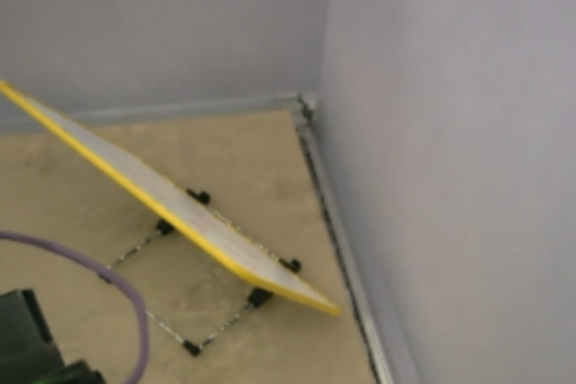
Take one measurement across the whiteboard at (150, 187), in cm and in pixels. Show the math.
Physical size ≈ 37.1 cm
Endpoints: (21, 90), (306, 305)
Size in pixels = √((306 - 21)² + (305 - 90)²) = 357 px
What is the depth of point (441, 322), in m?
0.907
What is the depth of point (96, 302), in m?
1.010
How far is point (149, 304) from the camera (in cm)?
101.5
